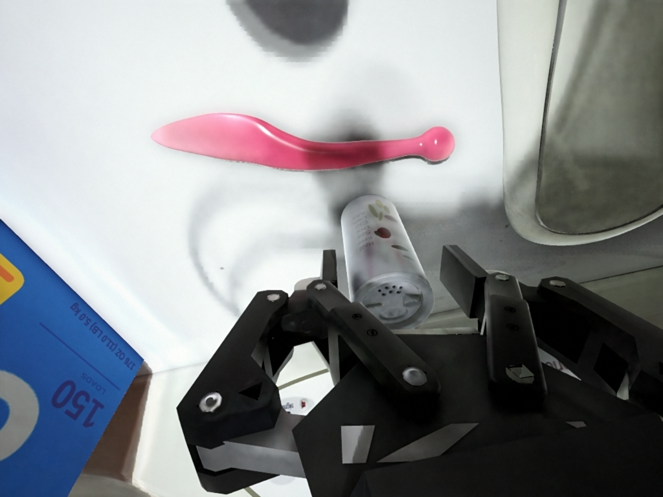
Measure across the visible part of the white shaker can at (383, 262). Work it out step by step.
Actual size ≈ 3.9 cm
Edges: (347, 279), (414, 249)
Apparent size = √((414 − 347)² + (279 − 249)²) = 73 px
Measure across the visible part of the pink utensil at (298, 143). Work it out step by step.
Actual size ≈ 18.1 cm
Edges: (150, 134), (451, 153)
Apparent size = √((451 − 150)² + (153 − 134)²) = 302 px
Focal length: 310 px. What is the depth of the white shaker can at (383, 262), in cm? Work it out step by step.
Depth = focal length × actual size ÷ apparent size = 310 × 3.9 ÷ 73 = 16.6 cm
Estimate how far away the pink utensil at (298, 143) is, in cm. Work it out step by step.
Depth = focal length × actual size ÷ apparent size = 310 × 18.1 ÷ 302 = 18.6 cm
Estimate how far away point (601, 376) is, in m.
0.101
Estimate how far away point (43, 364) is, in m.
0.221
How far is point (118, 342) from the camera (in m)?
0.285
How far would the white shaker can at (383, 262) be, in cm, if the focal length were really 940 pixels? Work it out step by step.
Depth = focal length × actual size ÷ apparent size = 940 × 3.9 ÷ 73 = 50.2 cm
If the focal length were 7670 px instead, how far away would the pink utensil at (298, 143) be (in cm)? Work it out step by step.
Depth = focal length × actual size ÷ apparent size = 7670 × 18.1 ÷ 302 = 459.7 cm
